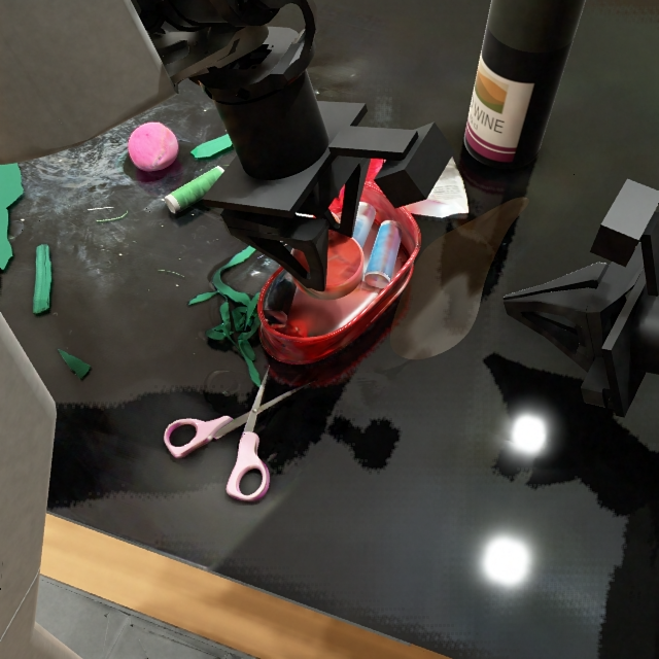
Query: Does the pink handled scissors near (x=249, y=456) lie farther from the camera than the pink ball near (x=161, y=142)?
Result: No
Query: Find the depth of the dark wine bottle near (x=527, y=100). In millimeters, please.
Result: 629
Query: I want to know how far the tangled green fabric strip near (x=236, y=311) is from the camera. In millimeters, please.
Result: 606
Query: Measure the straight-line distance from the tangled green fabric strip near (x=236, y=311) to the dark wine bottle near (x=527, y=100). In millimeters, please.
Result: 291
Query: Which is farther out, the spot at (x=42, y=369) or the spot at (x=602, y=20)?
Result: spot at (x=602, y=20)
